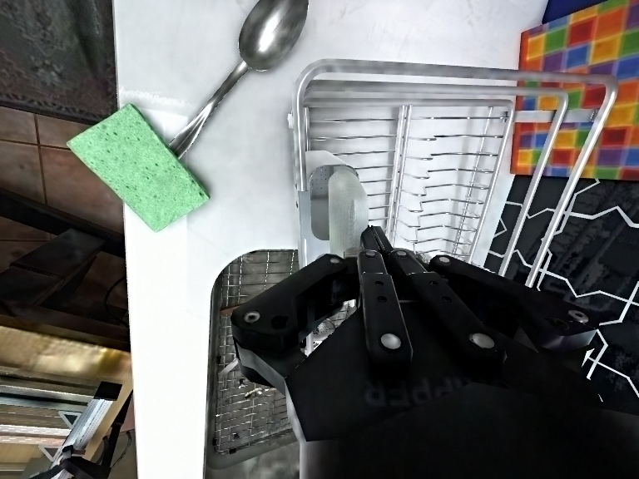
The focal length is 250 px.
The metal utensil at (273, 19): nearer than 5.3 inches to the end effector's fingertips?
Nope
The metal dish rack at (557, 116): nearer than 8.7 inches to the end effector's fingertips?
Nope
